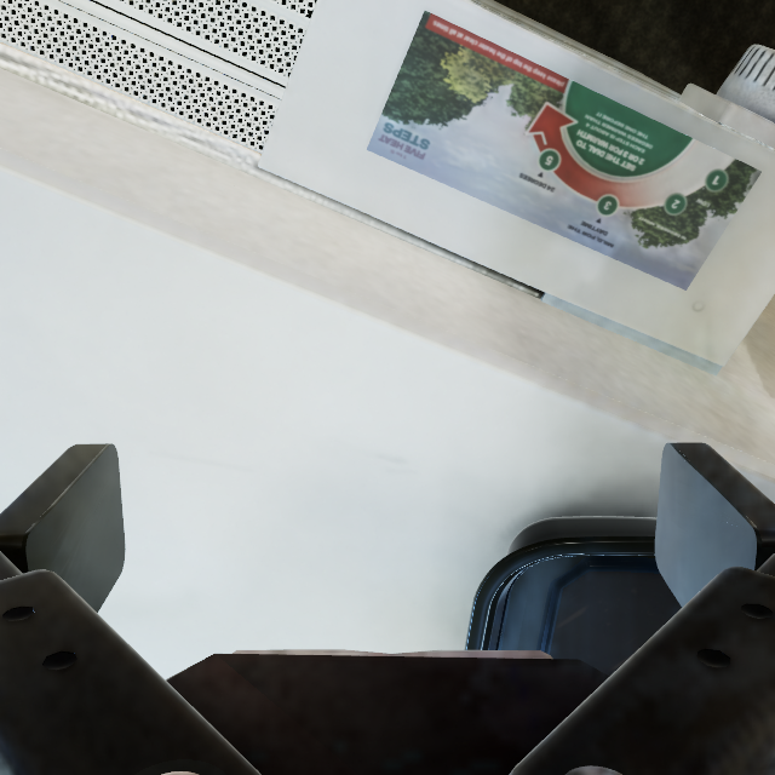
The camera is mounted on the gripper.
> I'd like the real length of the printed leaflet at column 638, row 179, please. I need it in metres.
Measured along its longest side, the printed leaflet at column 638, row 179 is about 0.202 m.
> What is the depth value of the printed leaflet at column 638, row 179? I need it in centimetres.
In this image, the depth of the printed leaflet at column 638, row 179 is roughly 47.4 cm.
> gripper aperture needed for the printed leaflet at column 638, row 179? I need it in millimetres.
The printed leaflet at column 638, row 179 is approximately 76 mm in width.
